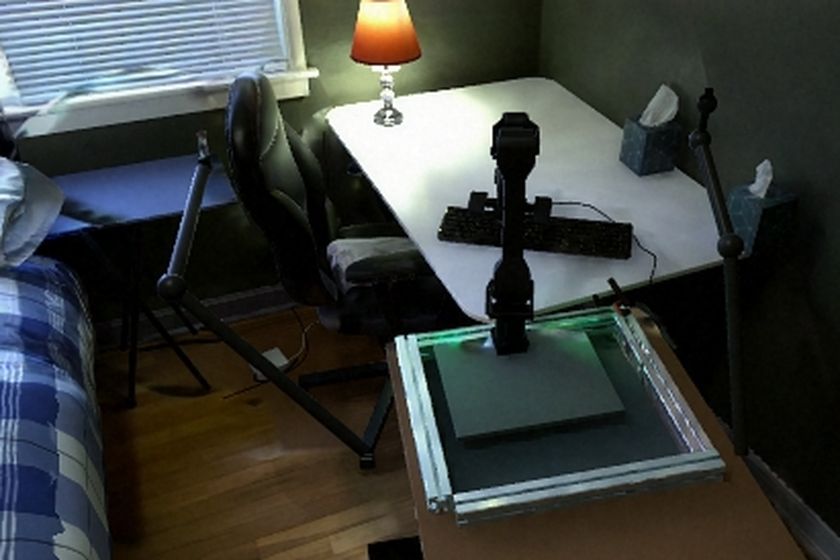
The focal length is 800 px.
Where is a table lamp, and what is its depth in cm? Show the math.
Position in the image: (372, 43)
Edge pixels: (351, 50), (410, 62)
Size in pixels = √((410 - 351)² + (62 - 50)²) = 60 px
Real size ≈ 17.3 cm
Distance from the camera = focal length × real size / size in pixels = 800 × 17.3 / 60 = 230.7 cm
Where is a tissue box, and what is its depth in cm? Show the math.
Position in the image: (638, 150)
Edge pixels: (621, 142), (678, 153)
Size in pixels = √((678 - 621)² + (153 - 142)²) = 58 px
Real size ≈ 15.4 cm
Distance from the camera = focal length × real size / size in pixels = 800 × 15.4 / 58 = 212.4 cm
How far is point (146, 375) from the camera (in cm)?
262.2
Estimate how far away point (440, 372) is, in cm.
149.4
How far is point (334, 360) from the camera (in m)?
2.68
